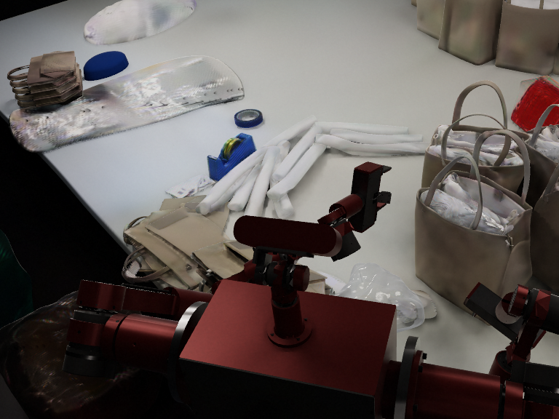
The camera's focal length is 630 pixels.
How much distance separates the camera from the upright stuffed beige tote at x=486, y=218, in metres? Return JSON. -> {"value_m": 1.55}
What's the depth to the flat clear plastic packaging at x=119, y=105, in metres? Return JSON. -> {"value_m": 2.99}
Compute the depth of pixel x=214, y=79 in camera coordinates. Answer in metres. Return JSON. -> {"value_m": 3.12}
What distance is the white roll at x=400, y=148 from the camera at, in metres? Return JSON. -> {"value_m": 2.39}
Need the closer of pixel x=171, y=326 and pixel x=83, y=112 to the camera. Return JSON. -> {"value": "pixel x=171, y=326"}
